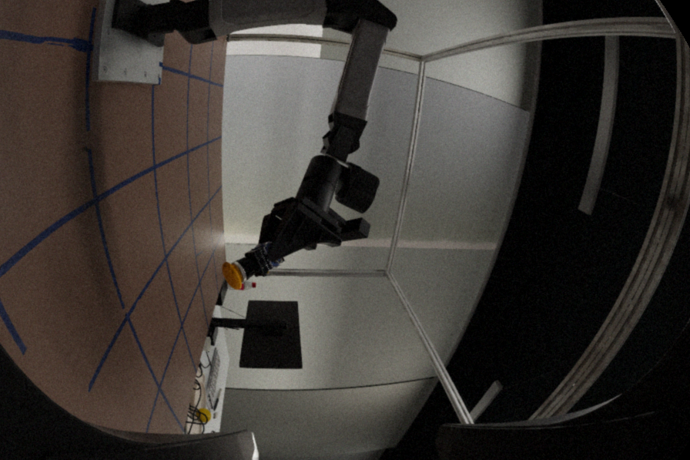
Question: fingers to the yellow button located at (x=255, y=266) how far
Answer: 28.7 centimeters

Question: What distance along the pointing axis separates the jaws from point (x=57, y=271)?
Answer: 17.1 centimeters

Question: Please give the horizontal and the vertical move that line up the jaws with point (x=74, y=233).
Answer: left by 37.4 centimeters, up by 5.3 centimeters

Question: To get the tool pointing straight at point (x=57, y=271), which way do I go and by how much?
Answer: left by 36.9 centimeters, up by 0.9 centimeters

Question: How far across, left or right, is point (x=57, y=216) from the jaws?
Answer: left by 36.7 centimeters

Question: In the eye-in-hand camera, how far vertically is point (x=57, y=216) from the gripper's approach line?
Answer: up by 8.2 centimeters

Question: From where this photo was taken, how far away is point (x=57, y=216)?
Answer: 25.5 centimeters

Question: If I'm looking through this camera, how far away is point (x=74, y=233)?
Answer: 29.6 centimeters

